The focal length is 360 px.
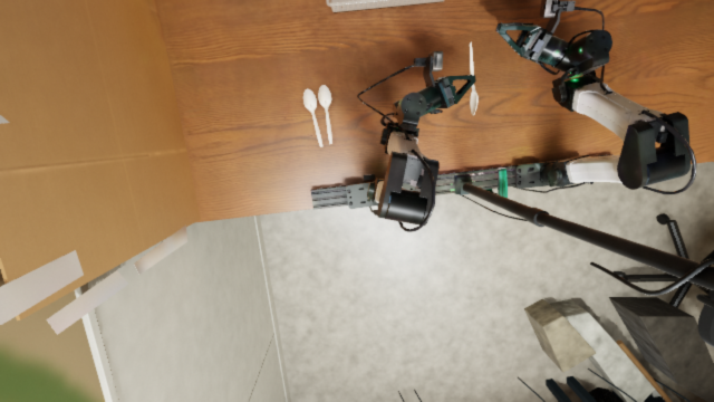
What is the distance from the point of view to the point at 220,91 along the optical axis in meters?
1.02

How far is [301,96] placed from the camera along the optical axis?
3.382ft

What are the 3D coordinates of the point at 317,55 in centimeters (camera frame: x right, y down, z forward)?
(-11.2, -41.3, 101.2)

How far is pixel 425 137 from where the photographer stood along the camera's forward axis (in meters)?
1.06

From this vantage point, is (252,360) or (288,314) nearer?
(252,360)

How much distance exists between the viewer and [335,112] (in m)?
1.04

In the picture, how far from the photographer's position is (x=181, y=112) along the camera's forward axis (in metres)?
1.03

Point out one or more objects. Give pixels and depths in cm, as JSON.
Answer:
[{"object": "white spoon", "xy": [326, 94], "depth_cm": 102.0}]

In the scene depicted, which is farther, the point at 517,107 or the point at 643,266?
the point at 643,266

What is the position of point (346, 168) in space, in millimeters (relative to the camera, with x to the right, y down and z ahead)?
(-32, -99, 1072)

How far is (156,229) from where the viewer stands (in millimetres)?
848

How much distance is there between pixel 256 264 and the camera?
1700 mm

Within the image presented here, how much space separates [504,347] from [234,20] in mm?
2053

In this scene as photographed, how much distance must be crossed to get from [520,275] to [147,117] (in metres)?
1.86

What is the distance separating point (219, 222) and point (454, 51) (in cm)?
97.6

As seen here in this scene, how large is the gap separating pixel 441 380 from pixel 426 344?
245mm

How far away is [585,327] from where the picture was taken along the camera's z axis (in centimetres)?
183.4

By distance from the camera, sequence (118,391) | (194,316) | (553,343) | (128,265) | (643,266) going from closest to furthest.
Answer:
(118,391) → (128,265) → (194,316) → (553,343) → (643,266)
